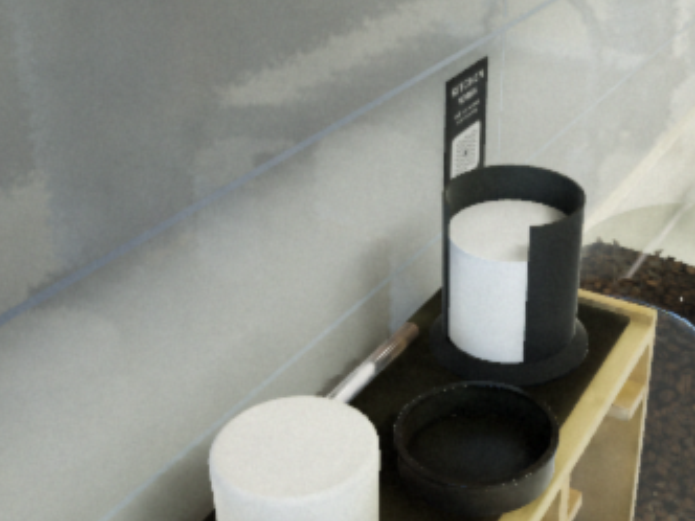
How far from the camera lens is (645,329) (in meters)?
0.525

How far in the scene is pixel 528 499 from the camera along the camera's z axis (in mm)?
415

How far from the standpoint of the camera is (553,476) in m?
0.433

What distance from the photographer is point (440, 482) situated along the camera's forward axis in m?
0.407

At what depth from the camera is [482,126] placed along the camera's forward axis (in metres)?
0.611

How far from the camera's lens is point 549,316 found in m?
0.476

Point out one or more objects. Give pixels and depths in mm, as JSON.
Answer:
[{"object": "round black cap", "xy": [495, 446], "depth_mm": 445}, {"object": "black cylindrical container", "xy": [507, 264], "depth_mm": 462}, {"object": "small white container", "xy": [298, 501], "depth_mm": 366}]

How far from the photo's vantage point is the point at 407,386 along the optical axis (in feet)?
1.602
